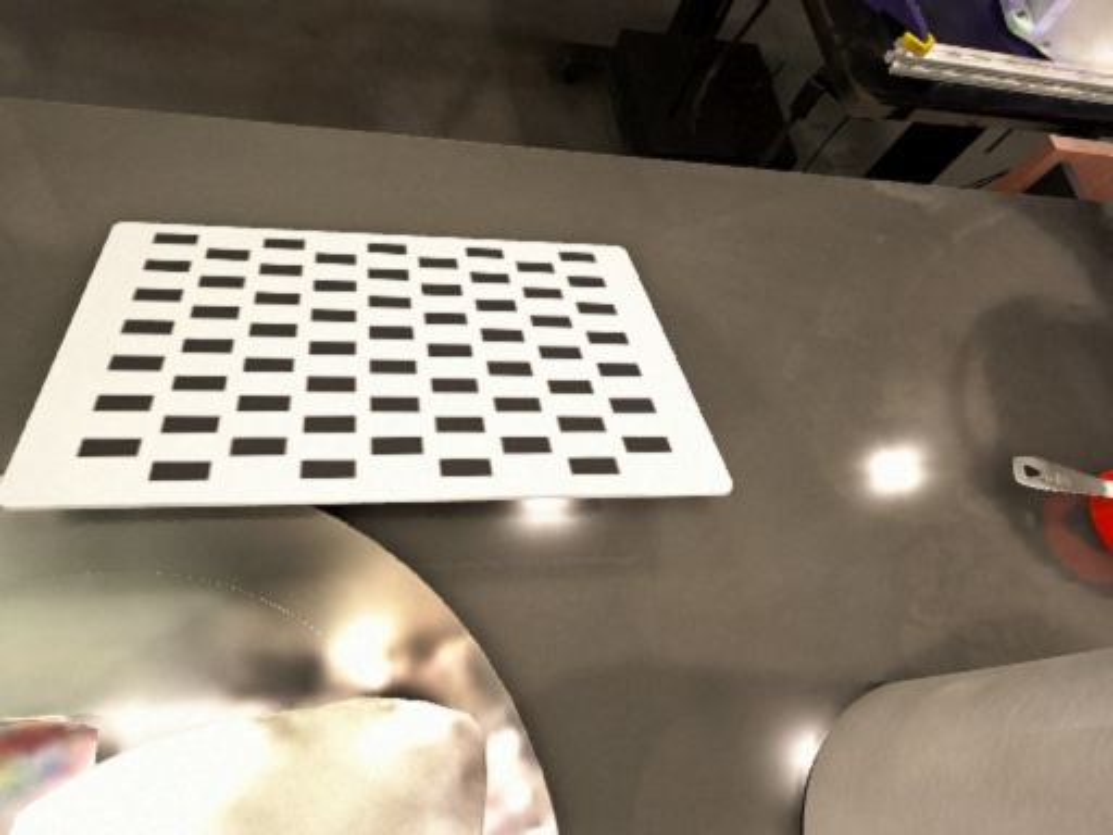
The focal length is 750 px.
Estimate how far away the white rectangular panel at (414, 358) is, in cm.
37.3
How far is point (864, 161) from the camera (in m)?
2.05
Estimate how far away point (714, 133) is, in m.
1.64
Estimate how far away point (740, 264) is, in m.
0.53
